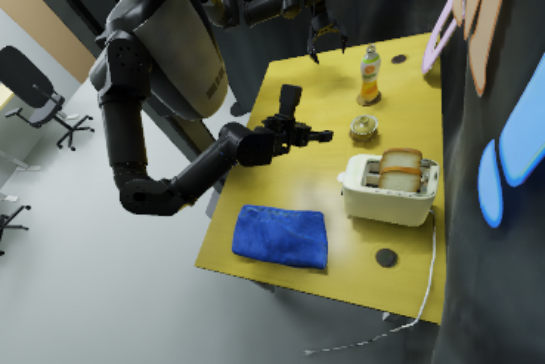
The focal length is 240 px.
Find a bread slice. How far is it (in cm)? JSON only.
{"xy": [399, 173], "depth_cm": 59.0}
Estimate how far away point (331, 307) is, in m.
1.363
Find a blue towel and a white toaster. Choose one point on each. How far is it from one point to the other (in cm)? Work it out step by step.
Blue towel: pixel (296, 237), depth ≈ 77.0 cm
White toaster: pixel (365, 169), depth ≈ 68.6 cm
Gap across the image ≈ 27.2 cm
Depth gap = 77.0 - 68.6 = 8.4 cm
Straight-line distance = sqrt(gap across the image^2 + depth gap^2) = sqrt(27.2^2 + 8.4^2) = 28.5 cm
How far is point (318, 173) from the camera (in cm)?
91.6
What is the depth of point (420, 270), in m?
0.661
